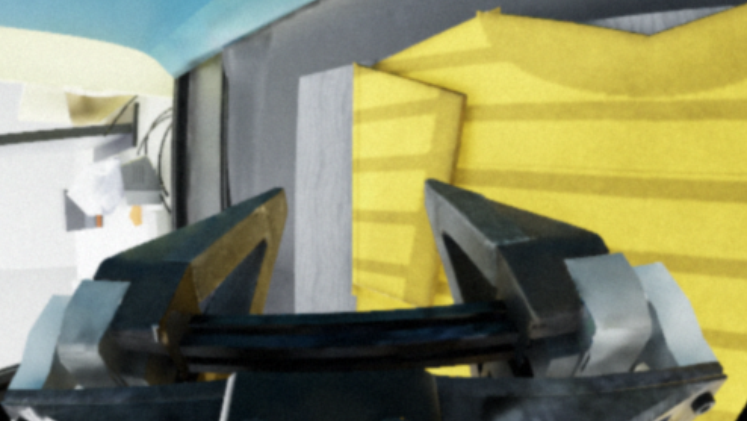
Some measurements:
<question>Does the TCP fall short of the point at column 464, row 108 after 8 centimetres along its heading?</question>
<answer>Nope.</answer>
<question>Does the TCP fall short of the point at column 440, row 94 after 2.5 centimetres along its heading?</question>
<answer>Yep.</answer>
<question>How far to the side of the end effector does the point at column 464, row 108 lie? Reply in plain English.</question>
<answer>Measured sideways from the fingers, the position of the point at column 464, row 108 is 4.9 centimetres right.</answer>
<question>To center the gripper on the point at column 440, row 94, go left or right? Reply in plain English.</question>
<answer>In this image, the point at column 440, row 94 sits on the gripper's right.</answer>
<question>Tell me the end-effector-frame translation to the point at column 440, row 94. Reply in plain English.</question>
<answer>The TCP reaches the point at column 440, row 94 after a tool-frame translation of 3.9 centimetres right, 1.9 centimetres up and 5.2 centimetres forward.</answer>
